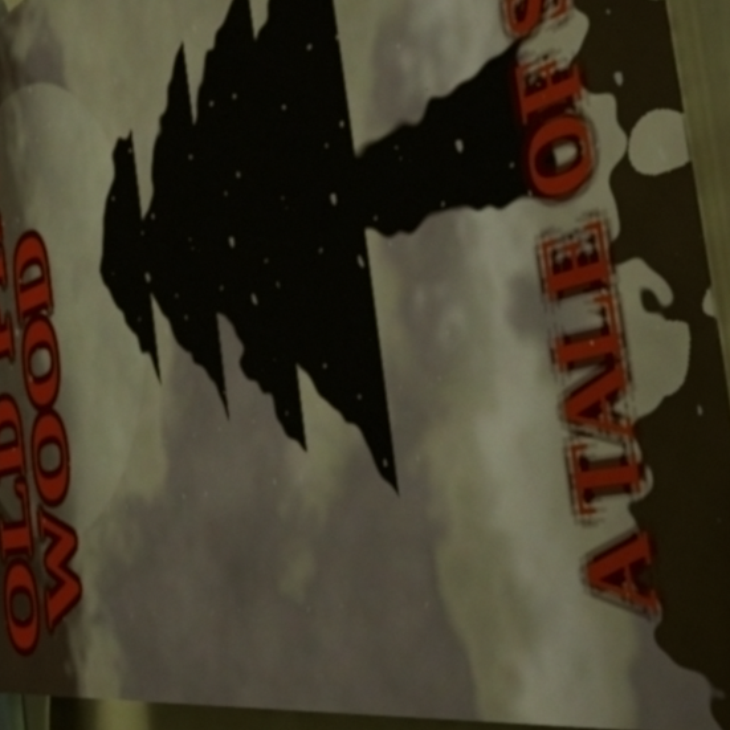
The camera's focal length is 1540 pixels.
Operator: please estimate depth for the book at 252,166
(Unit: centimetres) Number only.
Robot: 18.4
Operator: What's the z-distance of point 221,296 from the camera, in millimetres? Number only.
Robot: 191
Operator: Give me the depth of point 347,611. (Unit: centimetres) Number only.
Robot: 17.2
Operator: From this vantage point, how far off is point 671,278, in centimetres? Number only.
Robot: 13.1
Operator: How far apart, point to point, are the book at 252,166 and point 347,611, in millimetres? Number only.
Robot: 54
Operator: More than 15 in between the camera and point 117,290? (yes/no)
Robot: no
